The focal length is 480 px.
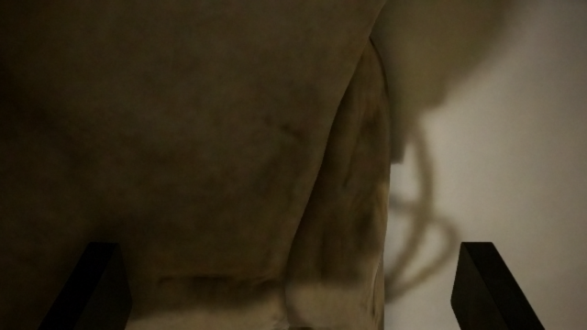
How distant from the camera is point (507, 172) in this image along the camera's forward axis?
0.537ft

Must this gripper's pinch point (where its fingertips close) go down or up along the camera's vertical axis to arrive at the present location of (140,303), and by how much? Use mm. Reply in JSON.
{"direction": "down", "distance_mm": 19}

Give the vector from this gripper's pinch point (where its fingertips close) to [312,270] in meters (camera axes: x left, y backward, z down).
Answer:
(-0.006, -0.015, 0.010)

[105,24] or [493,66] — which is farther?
[493,66]

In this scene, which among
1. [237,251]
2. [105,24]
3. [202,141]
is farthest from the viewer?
[237,251]

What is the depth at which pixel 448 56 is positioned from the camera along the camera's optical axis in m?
0.145

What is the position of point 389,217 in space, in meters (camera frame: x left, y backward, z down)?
(-0.034, -0.171, 0.019)

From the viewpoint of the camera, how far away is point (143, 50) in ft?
0.307

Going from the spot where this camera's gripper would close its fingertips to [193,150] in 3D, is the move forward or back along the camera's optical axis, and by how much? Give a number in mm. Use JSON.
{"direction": "back", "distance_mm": 25}

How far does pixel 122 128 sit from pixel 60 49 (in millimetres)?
21

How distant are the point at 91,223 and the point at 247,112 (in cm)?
4.9

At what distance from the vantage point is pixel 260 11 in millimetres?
91

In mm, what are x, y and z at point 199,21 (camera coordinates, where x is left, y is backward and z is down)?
(18, -91, -27)

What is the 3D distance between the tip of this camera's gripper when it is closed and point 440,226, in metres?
0.064

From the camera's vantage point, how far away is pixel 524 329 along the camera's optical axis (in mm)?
94

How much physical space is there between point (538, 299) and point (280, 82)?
0.488 ft

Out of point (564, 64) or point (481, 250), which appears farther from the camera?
point (564, 64)

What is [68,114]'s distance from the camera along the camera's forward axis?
0.330 ft

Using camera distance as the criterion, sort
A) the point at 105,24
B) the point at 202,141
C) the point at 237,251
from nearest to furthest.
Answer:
the point at 105,24 < the point at 202,141 < the point at 237,251

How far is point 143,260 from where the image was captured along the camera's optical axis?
0.441 ft

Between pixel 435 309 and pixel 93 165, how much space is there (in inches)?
5.59

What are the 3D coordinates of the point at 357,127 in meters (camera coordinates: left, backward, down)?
(-0.017, -0.131, -0.010)

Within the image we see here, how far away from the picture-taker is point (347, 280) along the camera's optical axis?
15.3 cm

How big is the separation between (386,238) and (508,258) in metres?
0.048

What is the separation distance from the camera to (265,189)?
0.412ft

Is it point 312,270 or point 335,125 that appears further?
point 312,270
